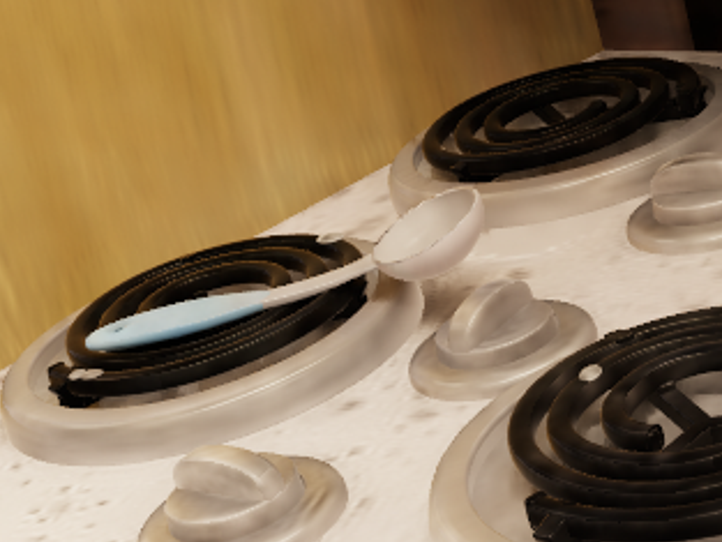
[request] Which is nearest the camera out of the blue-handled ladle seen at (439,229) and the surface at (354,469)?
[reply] surface at (354,469)
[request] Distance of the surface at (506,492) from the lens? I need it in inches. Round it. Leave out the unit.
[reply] 17
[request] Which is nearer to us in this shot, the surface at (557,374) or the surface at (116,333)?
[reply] surface at (557,374)
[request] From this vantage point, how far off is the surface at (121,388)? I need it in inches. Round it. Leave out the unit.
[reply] 21
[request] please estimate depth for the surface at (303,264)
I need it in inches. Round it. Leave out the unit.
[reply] 23
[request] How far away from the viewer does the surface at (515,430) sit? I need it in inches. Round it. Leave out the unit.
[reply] 17
